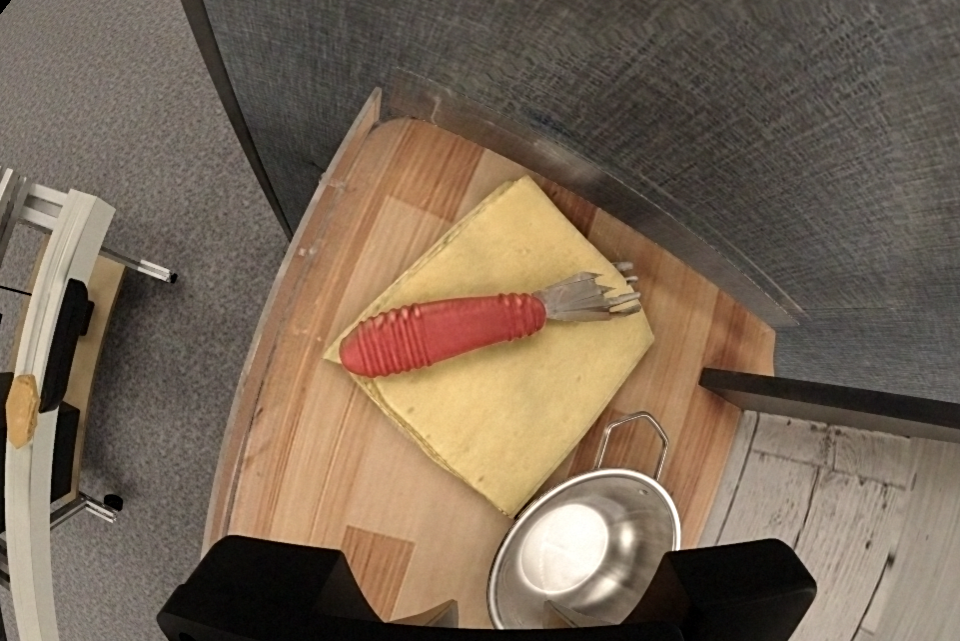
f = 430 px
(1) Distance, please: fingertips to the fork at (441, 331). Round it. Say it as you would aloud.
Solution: Four inches.
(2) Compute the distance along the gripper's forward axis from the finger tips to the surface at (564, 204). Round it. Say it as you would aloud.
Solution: Four inches.
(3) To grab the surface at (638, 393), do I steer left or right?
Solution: Right.
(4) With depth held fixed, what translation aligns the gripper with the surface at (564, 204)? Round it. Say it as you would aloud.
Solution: Right: one inch, up: six inches.
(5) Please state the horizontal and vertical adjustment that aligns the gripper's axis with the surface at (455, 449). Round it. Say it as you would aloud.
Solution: Left: one inch, up: two inches.
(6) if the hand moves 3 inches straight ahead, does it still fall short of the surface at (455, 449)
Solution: Nope.
